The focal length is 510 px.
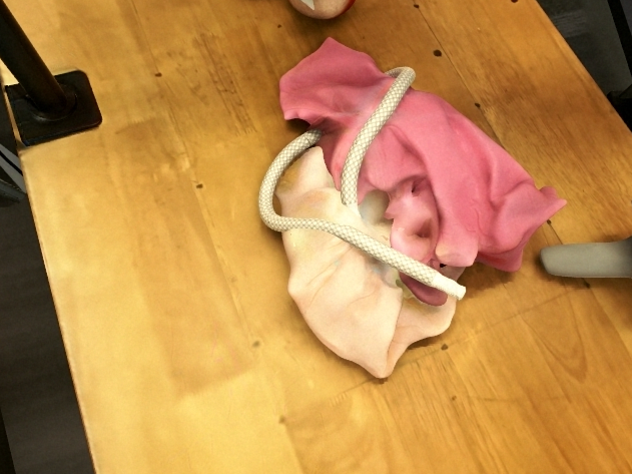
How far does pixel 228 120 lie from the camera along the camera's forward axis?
0.512 m

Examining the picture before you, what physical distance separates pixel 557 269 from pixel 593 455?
0.155m

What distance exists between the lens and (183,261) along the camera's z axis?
0.458 m

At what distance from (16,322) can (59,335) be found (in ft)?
0.380

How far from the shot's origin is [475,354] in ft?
1.457

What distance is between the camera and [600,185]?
512 mm

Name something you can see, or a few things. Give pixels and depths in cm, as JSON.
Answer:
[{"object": "pale pink cloth", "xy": [337, 302], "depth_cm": 39.8}, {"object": "white rope", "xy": [281, 225], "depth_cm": 43.4}]

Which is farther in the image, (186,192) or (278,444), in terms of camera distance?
(186,192)

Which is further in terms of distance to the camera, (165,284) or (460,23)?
(460,23)

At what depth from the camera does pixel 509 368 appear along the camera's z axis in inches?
17.38

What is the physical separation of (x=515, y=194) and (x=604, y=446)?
0.228 m

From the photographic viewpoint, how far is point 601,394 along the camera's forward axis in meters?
0.438

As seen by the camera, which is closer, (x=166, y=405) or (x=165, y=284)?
(x=166, y=405)

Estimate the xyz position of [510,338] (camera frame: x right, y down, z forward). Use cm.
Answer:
(17.2, 8.9, 45.1)

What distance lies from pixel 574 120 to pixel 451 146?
0.227 m

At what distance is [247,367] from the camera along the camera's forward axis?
429 millimetres

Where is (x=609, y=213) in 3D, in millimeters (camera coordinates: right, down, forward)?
(292, -23, 501)

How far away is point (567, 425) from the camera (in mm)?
428
